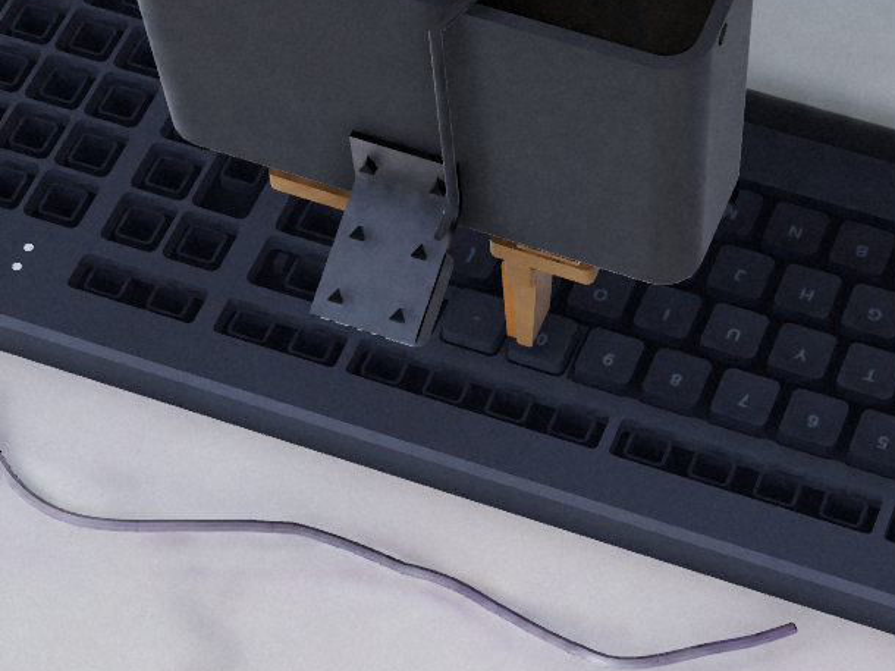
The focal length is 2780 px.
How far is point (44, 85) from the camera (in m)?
0.809
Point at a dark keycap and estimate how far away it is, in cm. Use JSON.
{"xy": [484, 317], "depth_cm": 75.3}
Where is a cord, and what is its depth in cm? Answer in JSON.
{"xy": [521, 623], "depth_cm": 72.5}
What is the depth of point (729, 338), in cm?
74.7
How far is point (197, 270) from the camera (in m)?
0.769
